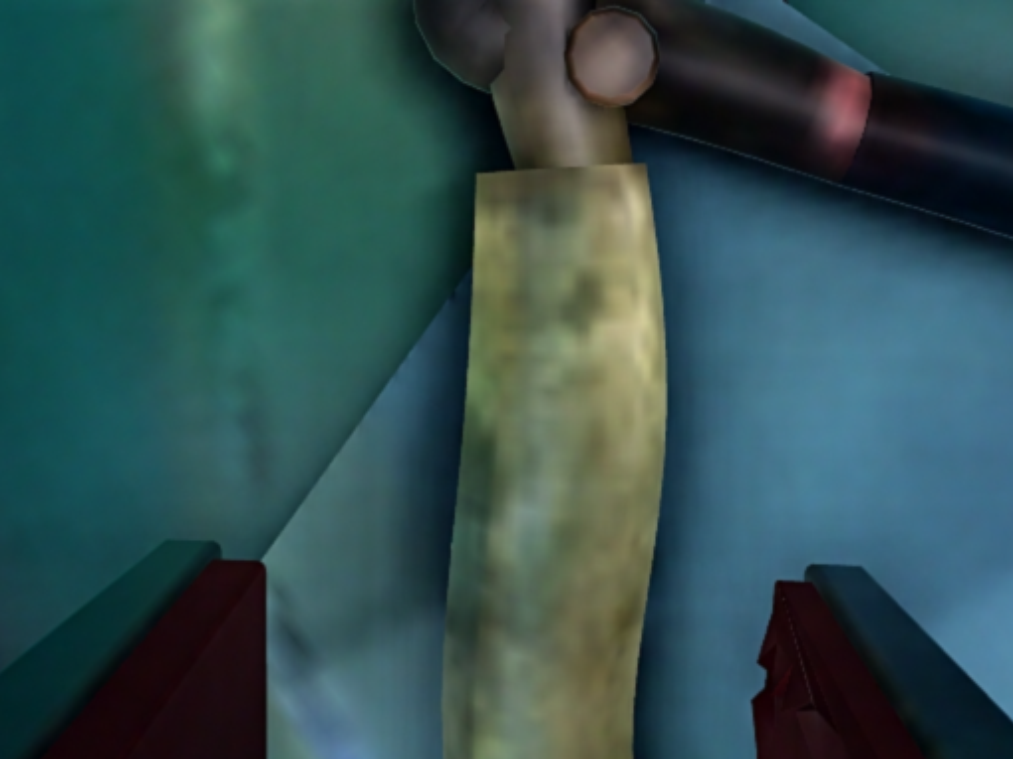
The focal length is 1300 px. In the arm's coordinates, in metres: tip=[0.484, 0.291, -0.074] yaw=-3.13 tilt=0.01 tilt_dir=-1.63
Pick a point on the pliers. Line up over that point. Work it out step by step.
Pliers: pixel (739, 78)
Spot straight below the gripper: (511, 667)
Error right in the picture ≈ 0.014 m
Error up in the picture ≈ 0.040 m
Picture right, in the arm's axes = (cos(yaw), sin(yaw)) = (cos(-3.13), sin(-3.13)) = (-1.000, -0.012)
Picture up, in the arm's axes = (-sin(yaw), cos(yaw)) = (0.012, -1.000)
Move = error right · picture right + error up · picture up = 0.014 · (-1.000, -0.012) + 0.040 · (0.012, -1.000) = (-0.014, -0.040) m
New position = tip + move = (0.484, 0.291) + (-0.014, -0.040) = (0.470, 0.251) m
Distance to move = √((-0.014)² + (-0.040)²) = 0.042 m
Lined up to begin with (within 0.02 m)? 0.042 ≥ 0.02, so no
